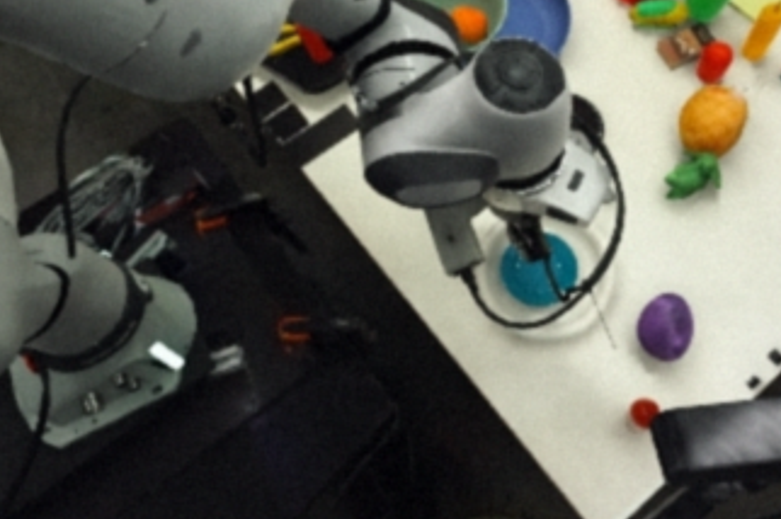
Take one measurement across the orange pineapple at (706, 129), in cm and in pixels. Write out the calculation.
Actual span ≈ 7.8 cm
Endpoints: (679, 117), (734, 143)
Span in the image = √((734 - 679)² + (143 - 117)²) = 61 px
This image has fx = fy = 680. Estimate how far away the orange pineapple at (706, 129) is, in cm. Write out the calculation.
Depth = focal length × actual span / span in the image = 680 × 7.8 / 61 = 87.0 cm
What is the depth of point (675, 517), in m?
0.48
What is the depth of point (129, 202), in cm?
96.6
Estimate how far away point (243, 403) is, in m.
0.86
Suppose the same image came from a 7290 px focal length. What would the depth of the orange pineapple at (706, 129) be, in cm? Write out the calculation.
Depth = focal length × actual span / span in the image = 7290 × 7.8 / 61 = 932.2 cm
